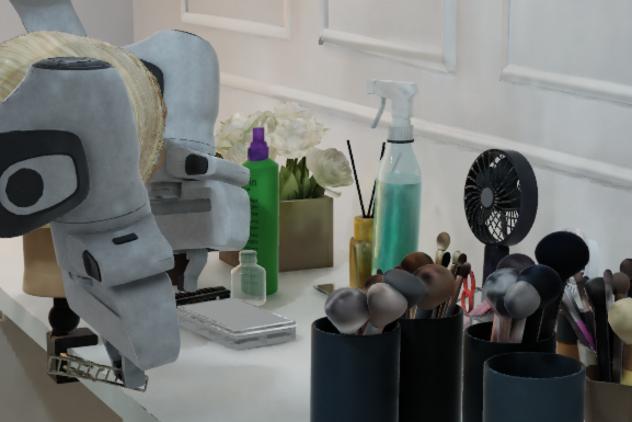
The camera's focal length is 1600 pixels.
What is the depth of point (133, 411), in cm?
150.1
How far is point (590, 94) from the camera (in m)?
1.794
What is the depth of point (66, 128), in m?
1.306
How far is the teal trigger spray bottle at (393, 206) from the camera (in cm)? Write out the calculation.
Actual size ≈ 5.5 cm
Edges: (374, 206), (421, 208)
Size in pixels = √((421 − 374)² + (208 − 206)²) = 47 px
Depth = focal length × actual size ÷ size in pixels = 1600 × 5.5 ÷ 47 = 187.2 cm
